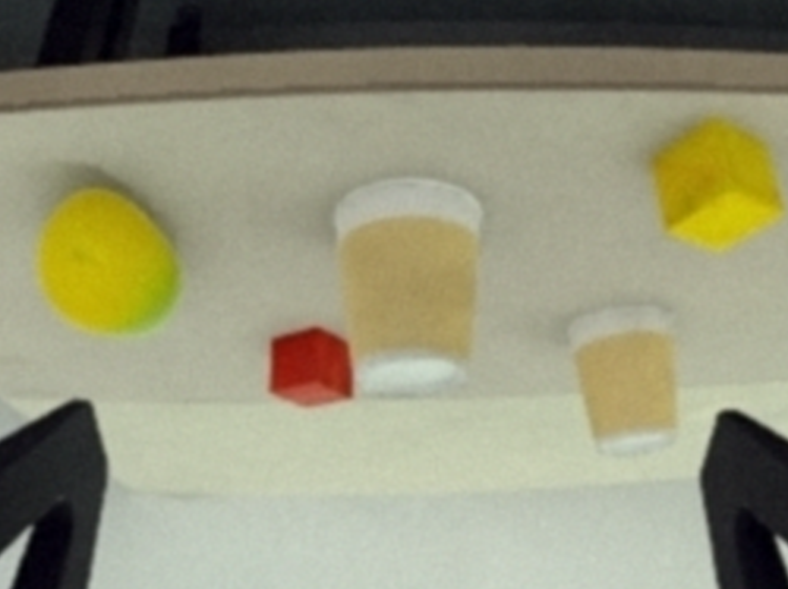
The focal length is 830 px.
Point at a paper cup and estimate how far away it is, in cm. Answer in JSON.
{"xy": [430, 266], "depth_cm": 35.6}
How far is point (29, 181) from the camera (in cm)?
35.3
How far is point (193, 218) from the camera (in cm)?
39.2
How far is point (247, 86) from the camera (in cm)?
31.9
